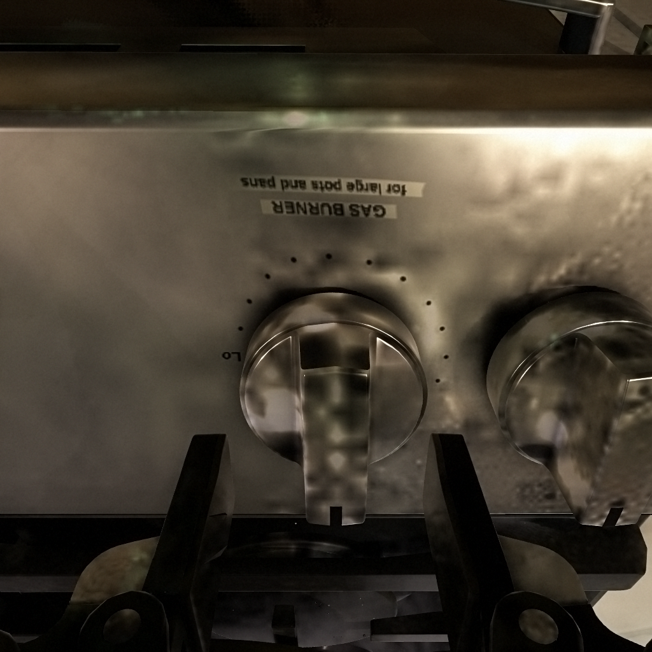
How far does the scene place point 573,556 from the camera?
7.93 inches

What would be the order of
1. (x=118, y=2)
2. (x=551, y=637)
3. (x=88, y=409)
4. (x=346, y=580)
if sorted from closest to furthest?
(x=551, y=637), (x=88, y=409), (x=346, y=580), (x=118, y=2)

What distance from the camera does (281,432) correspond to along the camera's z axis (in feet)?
0.500

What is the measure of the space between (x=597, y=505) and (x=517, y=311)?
5.4 centimetres

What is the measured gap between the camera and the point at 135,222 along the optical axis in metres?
0.145

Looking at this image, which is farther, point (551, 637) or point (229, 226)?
point (229, 226)

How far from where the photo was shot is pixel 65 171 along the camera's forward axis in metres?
0.139

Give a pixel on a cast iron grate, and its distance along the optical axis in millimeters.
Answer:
(346, 574), 197 millimeters

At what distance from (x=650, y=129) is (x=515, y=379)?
68 millimetres

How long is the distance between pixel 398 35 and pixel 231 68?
143mm

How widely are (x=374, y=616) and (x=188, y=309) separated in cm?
23.0

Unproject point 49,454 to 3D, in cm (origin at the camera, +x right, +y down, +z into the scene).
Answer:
(-9.1, 4.2, 18.5)

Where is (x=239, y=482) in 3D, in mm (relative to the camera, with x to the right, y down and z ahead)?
(-30, 53, 191)

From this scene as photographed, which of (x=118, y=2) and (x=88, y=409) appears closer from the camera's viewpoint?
(x=88, y=409)

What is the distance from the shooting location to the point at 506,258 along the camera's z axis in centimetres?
15.1

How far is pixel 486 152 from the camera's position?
0.448 ft

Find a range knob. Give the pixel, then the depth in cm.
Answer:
(340, 358), 12.4 cm

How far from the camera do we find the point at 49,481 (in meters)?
0.190

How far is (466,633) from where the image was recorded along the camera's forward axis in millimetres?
91
